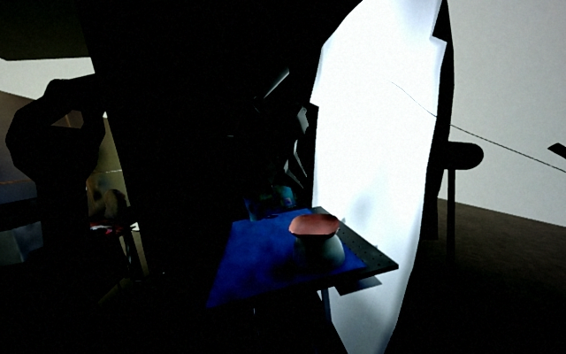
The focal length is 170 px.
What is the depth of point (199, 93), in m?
0.267
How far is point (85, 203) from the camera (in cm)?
29.8
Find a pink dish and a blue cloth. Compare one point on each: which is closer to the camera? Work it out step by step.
Pink dish: pixel (308, 224), depth ≈ 51.8 cm
Blue cloth: pixel (266, 266), depth ≈ 46.5 cm
Comparison: 46.5 < 51.8
Closer: blue cloth
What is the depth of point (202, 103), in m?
0.240
